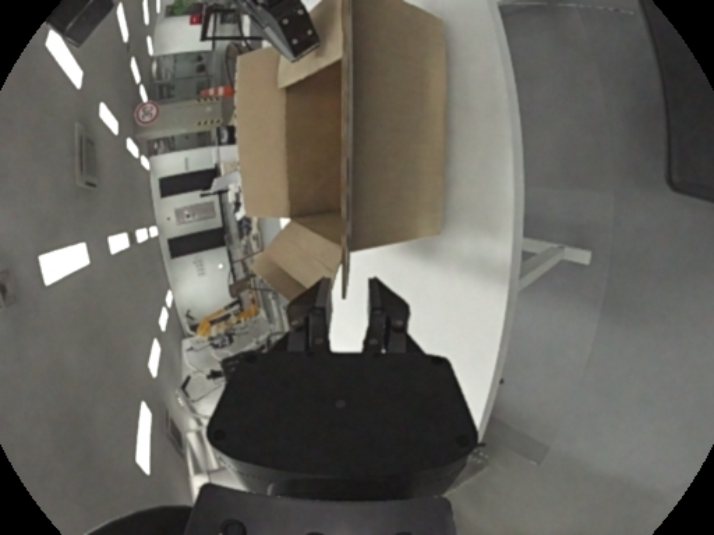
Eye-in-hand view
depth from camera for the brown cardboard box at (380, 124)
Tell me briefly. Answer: About 0.180 m.
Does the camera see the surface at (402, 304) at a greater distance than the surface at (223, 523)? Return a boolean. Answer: true
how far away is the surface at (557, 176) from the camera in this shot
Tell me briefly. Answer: The camera is 0.727 m from the surface at (557, 176).
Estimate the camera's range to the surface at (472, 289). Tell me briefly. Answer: It's about 0.239 m away.
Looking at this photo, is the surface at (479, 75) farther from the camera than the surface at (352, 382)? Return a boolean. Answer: true
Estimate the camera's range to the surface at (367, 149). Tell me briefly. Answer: Its depth is about 0.183 m.
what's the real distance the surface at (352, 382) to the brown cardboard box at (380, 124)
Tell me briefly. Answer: ~0.172 m
